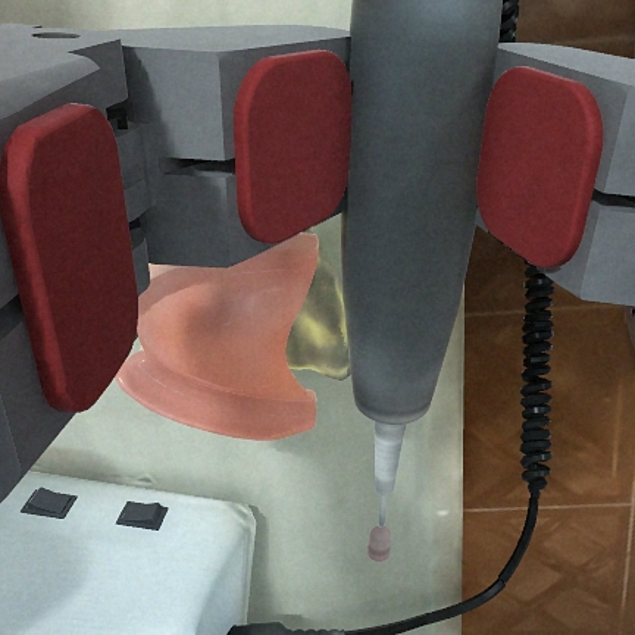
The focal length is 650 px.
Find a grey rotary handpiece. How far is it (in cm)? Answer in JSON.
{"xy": [393, 55], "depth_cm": 11.4}
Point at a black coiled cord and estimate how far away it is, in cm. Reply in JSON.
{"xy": [534, 429], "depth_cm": 28.6}
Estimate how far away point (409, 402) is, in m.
0.154
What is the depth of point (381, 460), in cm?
17.2
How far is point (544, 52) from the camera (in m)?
0.119
